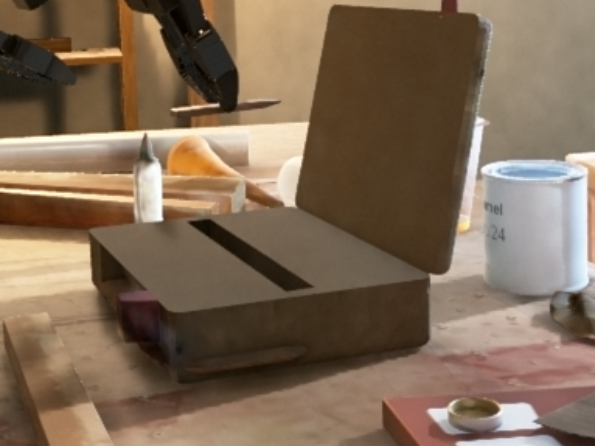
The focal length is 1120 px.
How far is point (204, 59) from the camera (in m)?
1.031
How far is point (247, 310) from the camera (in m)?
0.941
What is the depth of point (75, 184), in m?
1.576
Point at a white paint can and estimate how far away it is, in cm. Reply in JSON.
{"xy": [522, 209], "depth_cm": 114.0}
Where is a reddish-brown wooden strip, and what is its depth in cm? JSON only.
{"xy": [61, 207], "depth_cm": 149.9}
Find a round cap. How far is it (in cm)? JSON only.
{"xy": [477, 415], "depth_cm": 79.5}
